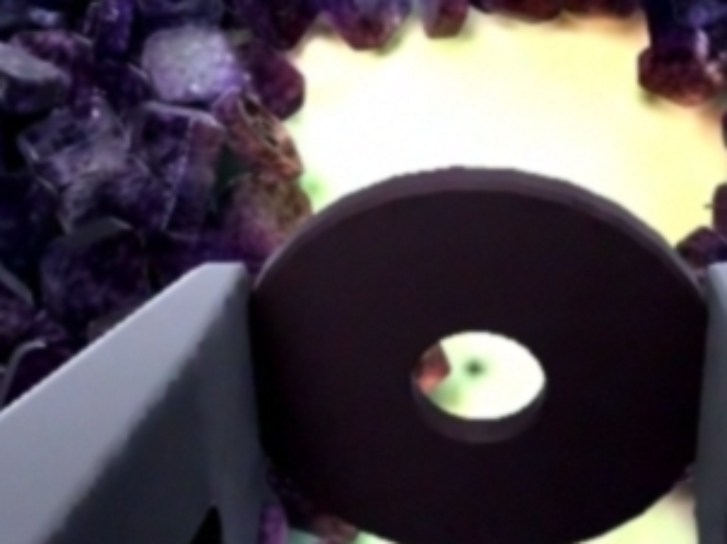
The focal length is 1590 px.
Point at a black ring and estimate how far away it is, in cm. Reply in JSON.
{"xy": [595, 330], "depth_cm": 9.3}
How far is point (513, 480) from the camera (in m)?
0.099
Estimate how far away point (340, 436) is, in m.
0.098
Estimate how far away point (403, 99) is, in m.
0.371
